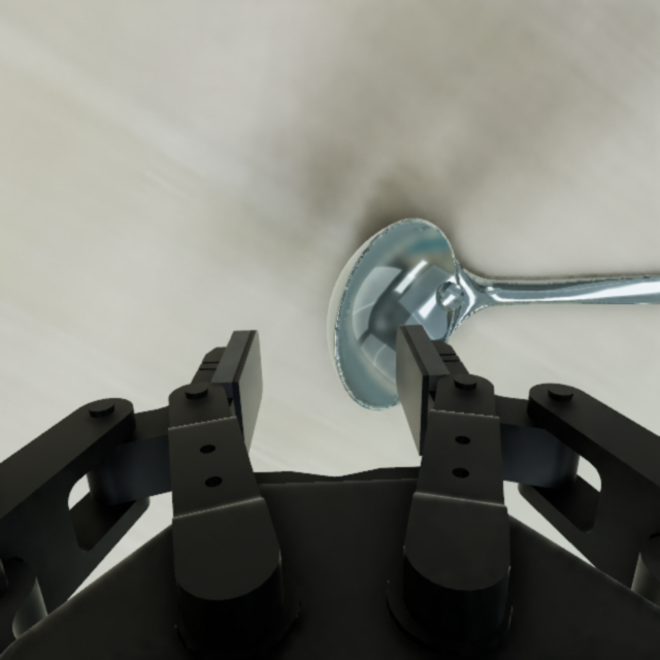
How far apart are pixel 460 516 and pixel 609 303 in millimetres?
191

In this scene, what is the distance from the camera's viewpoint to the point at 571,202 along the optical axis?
21.3 cm

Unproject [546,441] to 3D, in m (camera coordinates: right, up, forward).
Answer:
(0.044, -0.023, 0.108)

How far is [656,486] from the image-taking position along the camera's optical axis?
8.3 centimetres

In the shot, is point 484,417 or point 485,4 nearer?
point 484,417

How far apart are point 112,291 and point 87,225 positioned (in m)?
0.028

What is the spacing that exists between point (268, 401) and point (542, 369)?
12.5 cm

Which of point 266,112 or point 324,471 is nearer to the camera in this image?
point 266,112

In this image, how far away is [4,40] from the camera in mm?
188

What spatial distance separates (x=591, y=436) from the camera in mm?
95

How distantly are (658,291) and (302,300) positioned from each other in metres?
0.149

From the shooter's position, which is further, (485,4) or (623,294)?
(623,294)

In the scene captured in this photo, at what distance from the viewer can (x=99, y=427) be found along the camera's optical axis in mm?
103

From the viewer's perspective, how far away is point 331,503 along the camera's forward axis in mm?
82

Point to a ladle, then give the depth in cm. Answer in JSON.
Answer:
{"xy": [393, 263], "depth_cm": 21.2}

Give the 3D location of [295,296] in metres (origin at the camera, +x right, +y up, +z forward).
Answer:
(-0.015, 0.014, 0.225)

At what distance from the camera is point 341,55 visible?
0.630ft

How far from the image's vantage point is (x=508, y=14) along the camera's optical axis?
7.42 inches
